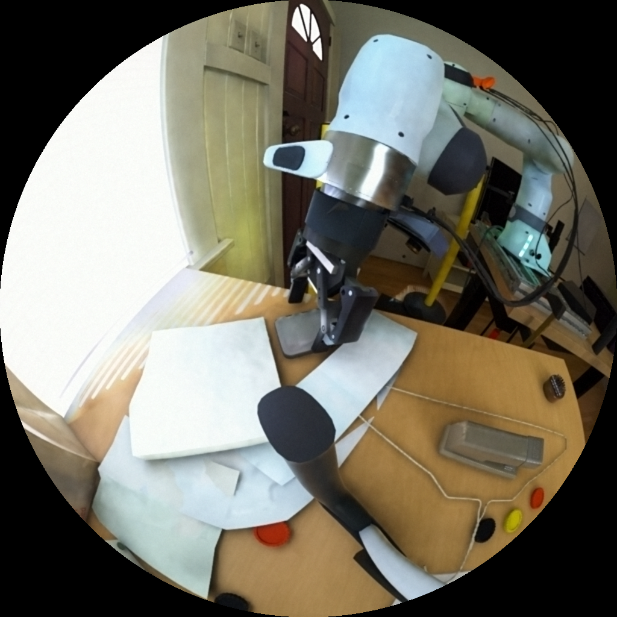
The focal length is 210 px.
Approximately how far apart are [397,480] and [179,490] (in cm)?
21.0

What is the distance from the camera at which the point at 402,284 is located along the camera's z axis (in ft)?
5.29

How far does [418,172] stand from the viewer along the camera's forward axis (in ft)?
0.62

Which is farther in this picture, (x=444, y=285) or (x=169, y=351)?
(x=444, y=285)

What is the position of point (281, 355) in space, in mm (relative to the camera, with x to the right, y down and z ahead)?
(-33, 57, 253)

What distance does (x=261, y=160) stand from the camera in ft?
1.98

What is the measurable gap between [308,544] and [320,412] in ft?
0.56

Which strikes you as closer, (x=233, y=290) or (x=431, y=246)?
(x=431, y=246)

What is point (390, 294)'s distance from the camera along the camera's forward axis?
1.51 metres

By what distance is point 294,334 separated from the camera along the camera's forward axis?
264mm

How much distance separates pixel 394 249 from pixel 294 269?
177.2cm

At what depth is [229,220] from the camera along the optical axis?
566 millimetres

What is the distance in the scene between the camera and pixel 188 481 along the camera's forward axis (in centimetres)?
13.2

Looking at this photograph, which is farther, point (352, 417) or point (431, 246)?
point (352, 417)

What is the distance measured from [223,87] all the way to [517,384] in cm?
87.6

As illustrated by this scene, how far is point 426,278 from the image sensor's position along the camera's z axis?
169.6 centimetres

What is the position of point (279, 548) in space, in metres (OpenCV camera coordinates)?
(-0.026, 0.210, 0.099)
